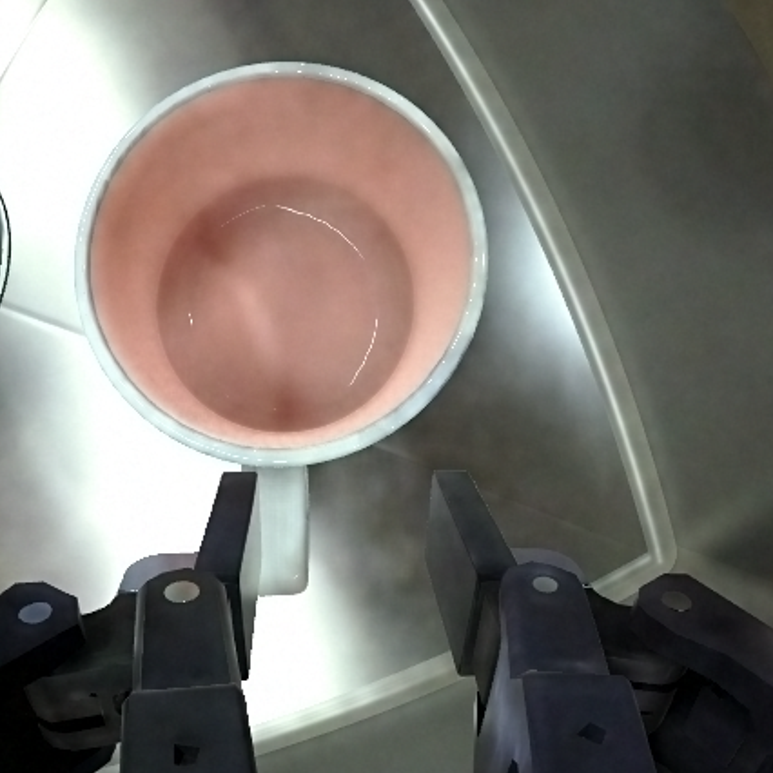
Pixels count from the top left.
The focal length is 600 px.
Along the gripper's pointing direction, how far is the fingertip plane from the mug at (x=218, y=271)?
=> 12.1 cm
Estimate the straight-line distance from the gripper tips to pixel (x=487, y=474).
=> 12.5 cm
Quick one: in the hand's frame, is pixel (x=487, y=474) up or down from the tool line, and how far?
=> 4.0 cm down
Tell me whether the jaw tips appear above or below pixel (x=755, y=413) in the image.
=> Below
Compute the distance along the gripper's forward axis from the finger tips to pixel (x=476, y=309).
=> 2.8 cm
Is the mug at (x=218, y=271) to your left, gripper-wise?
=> Yes
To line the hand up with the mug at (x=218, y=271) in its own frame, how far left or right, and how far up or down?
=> 4.2 cm to the left / 3.6 cm up
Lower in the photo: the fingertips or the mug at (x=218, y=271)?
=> The fingertips
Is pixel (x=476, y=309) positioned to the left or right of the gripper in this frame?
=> Right
